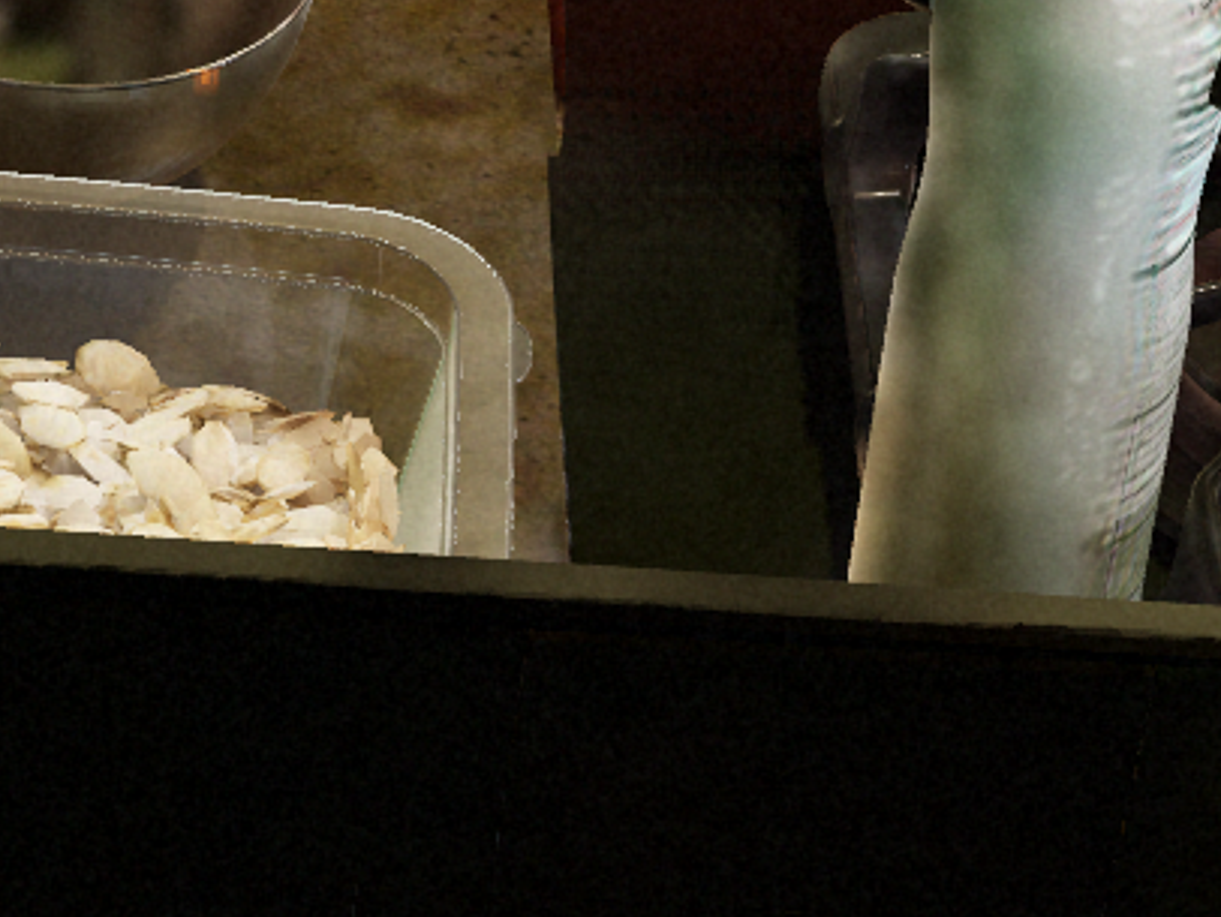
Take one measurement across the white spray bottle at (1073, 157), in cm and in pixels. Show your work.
Real size ≈ 4.7 cm
Endpoints: (929, 136), (1202, 177)
Size in pixels = sqrt((1202 - 929)^2 + (177 - 136)^2) = 276 px
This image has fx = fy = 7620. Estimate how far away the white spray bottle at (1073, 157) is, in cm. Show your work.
Depth = focal length * real size / size in pixels = 7620 * 4.7 / 276 = 129.8 cm
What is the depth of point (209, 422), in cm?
159.8
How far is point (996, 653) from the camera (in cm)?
116.6
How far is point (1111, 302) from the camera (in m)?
1.291
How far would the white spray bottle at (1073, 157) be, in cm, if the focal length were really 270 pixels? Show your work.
Depth = focal length * real size / size in pixels = 270 * 4.7 / 276 = 4.6 cm
